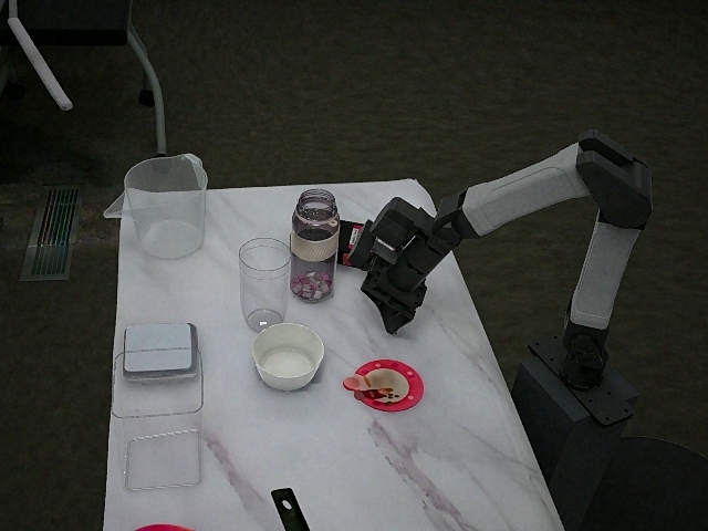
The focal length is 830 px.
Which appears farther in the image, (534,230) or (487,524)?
(534,230)

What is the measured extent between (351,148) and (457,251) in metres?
0.695

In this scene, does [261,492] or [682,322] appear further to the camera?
[682,322]

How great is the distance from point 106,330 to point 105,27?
3.662 feet

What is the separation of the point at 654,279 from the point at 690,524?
112.5 centimetres

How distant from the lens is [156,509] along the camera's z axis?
3.737 ft

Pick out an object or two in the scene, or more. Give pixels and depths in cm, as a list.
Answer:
- white bowl (290, 368): 135.6 cm
- red round coaster (387, 376): 135.9 cm
- clear square container (173, 447): 109.9 cm
- transparent candy jar (308, 268): 142.6 cm
- transparent cup (263, 284): 132.5 cm
- translucent plastic pitcher (164, 224): 147.6 cm

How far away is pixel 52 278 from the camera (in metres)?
2.521

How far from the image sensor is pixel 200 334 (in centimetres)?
140.1

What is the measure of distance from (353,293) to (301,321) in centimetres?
12.1

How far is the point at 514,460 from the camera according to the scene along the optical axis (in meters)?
1.256

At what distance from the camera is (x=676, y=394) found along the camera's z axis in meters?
2.372

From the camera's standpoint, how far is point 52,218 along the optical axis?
2.742 m

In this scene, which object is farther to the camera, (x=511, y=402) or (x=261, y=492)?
(x=511, y=402)

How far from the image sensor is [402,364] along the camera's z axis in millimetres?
1383

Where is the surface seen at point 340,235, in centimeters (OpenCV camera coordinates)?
(-2.6, -5.8, 158.1)

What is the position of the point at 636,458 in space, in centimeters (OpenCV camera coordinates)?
(64.5, 44.1, 191.4)

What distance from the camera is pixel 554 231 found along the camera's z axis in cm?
291.5
